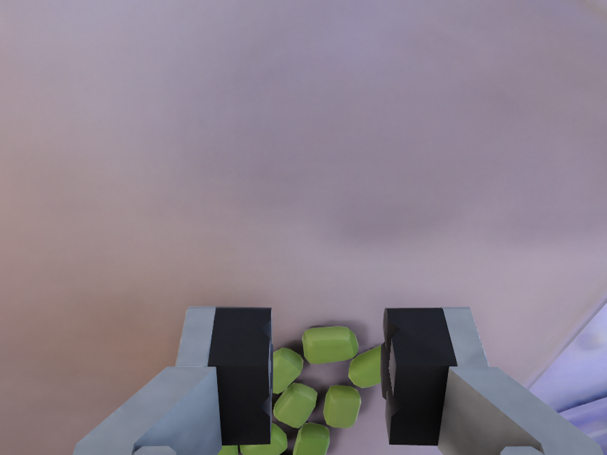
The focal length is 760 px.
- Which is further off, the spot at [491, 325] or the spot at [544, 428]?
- the spot at [491, 325]
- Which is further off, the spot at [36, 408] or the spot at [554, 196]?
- the spot at [36, 408]
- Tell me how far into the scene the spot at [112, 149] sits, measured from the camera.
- 147 mm
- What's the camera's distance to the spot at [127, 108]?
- 142 mm
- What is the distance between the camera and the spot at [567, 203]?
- 153 mm
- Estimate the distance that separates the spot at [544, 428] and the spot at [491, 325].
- 66 mm
